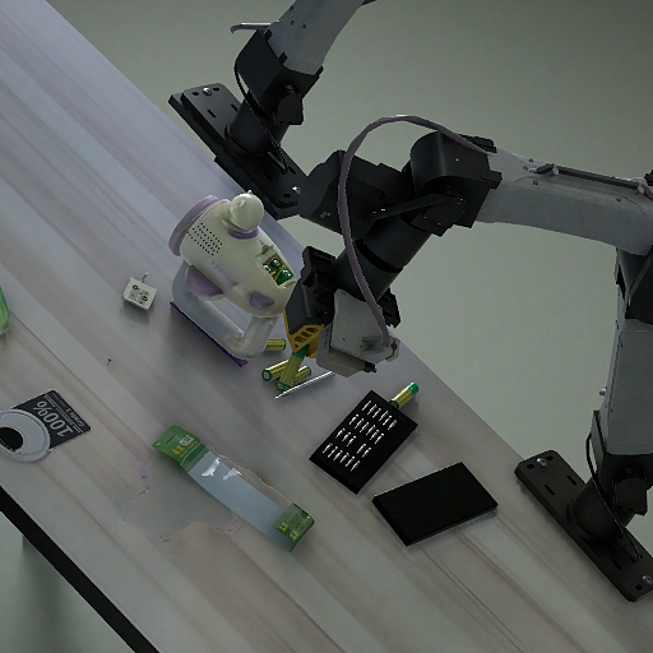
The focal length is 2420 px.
* **estimated depth of the black screwdriver bit case at (x=378, y=429) (meters):** 2.60
* **the black case lid at (x=430, y=510) depth (from camera) (meters):** 2.54
* **closest to lens, the small light-grey square plate at (x=140, y=293) or point (x=529, y=325):** small light-grey square plate at (x=140, y=293)
* **point (x=102, y=624) distance from viewpoint (meters):** 3.25
* **point (x=64, y=587) camera depth (meters):** 3.27
